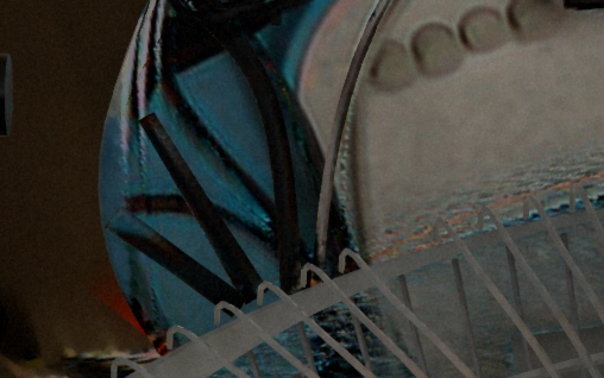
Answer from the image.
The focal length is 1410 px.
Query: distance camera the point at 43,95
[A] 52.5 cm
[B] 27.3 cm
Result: A
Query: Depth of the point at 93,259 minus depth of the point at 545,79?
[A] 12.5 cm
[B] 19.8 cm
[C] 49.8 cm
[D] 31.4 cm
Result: A
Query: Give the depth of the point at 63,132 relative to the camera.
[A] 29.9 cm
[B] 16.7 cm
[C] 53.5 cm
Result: C
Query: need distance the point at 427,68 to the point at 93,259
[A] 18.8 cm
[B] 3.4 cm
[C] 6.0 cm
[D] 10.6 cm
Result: A
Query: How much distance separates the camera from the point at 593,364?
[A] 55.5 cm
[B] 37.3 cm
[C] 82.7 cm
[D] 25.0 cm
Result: D
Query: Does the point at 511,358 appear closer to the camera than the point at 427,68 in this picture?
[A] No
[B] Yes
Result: A
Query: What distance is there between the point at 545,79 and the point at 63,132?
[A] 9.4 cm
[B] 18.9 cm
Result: B
